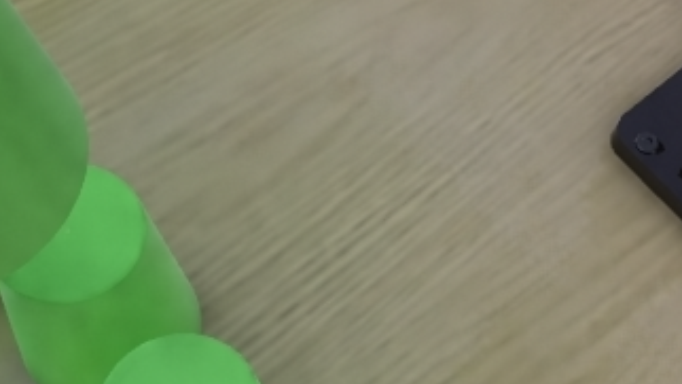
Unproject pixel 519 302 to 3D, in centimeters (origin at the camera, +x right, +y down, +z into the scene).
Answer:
(6.8, 4.2, 38.6)

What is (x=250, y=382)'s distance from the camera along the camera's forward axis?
281 millimetres

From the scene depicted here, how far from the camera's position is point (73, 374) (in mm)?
333

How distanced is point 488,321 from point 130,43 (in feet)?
0.593

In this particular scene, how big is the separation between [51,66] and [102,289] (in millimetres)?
104

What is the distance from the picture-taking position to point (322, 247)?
39.2cm

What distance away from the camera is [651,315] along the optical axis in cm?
38.6

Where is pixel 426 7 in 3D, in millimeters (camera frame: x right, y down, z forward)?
(37, -79, 442)

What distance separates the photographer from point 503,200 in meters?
0.404

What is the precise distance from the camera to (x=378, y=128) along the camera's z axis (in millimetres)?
415

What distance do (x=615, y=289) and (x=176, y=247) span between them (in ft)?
0.549

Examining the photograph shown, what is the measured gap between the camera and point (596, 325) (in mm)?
383

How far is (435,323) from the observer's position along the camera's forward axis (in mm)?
380

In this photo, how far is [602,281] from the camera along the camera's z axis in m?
0.391

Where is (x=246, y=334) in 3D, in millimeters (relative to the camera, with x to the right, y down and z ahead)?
(-33, 51, 375)
